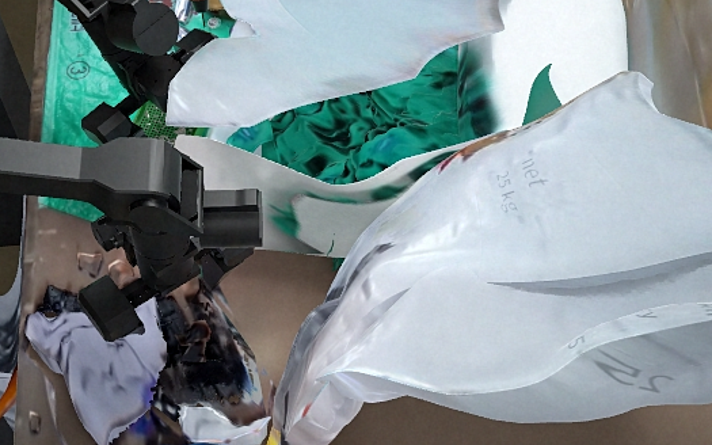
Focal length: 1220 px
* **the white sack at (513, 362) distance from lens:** 1040 millimeters
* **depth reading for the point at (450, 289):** 1144 millimeters
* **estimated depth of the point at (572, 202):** 1136 millimeters
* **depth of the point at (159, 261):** 1210 millimeters
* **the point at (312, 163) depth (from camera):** 1498 millimeters
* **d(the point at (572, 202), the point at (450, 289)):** 139 millimeters
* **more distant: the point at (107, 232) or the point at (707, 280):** The point at (107, 232)
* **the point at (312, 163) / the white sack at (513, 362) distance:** 531 millimeters
